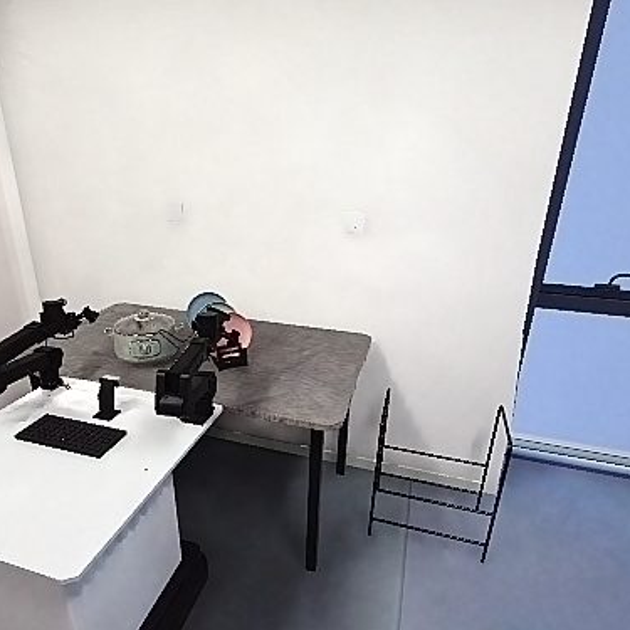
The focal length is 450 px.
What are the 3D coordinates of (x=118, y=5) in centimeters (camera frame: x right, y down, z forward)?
(-83.8, -129.6, 191.5)

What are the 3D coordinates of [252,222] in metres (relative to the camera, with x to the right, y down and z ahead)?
(-0.295, -0.416, 2.073)

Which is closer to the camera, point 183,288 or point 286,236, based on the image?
point 286,236

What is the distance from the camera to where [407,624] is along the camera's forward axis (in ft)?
5.158

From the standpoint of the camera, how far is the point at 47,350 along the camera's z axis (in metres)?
1.482

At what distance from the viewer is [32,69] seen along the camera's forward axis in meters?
2.098

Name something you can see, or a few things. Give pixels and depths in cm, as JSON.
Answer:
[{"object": "keyboard", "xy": [52, 425], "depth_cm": 128.7}, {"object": "cooking pot", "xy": [150, 346], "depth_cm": 167.7}]

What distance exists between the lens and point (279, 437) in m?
2.424

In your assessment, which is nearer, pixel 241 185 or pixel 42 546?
pixel 42 546

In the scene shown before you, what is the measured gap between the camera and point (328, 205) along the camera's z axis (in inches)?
77.47

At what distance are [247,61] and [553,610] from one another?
241.2 centimetres

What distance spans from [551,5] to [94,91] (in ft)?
6.066

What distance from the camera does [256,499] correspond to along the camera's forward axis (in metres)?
2.089

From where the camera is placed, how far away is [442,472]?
2245mm

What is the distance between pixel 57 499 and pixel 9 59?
2.147 meters

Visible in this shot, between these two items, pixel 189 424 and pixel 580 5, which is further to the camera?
pixel 580 5

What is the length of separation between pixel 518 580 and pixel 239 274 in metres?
1.744

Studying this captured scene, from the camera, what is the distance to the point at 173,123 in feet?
6.616
